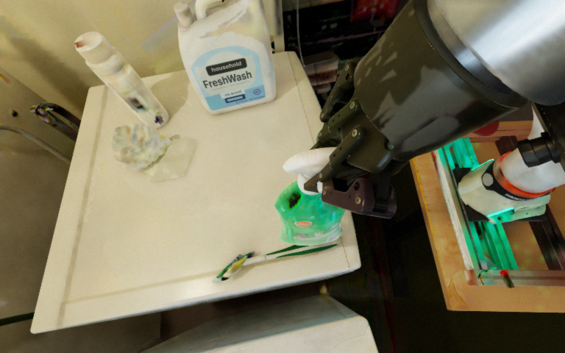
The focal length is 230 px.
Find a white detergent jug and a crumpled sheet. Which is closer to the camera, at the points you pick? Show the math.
White detergent jug: pixel (213, 61), depth ≈ 52.8 cm
Crumpled sheet: pixel (165, 162), depth ≈ 60.2 cm
Compare the depths: 52.8 < 60.2
Closer: white detergent jug
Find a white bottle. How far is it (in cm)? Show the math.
Position in the image: (117, 67)
Opposite edges: (118, 97), (141, 78)
Apparent span = sqrt((141 - 118)^2 + (97 - 78)^2) = 30 px
Actual span ≈ 7.2 cm
Depth = focal length * actual span / apparent span = 230 * 7.2 / 30 = 55.2 cm
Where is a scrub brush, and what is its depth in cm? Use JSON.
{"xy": [230, 271], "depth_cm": 45.3}
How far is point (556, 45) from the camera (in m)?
0.07
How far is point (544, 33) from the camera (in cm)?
7.1
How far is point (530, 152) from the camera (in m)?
0.14
